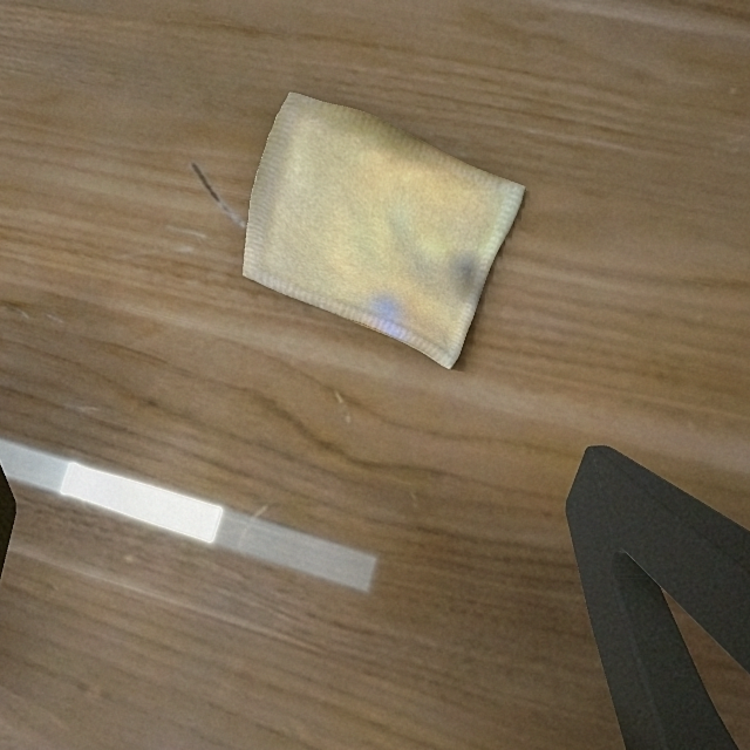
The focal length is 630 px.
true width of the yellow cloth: 9.9 centimeters
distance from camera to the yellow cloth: 23.9 centimeters
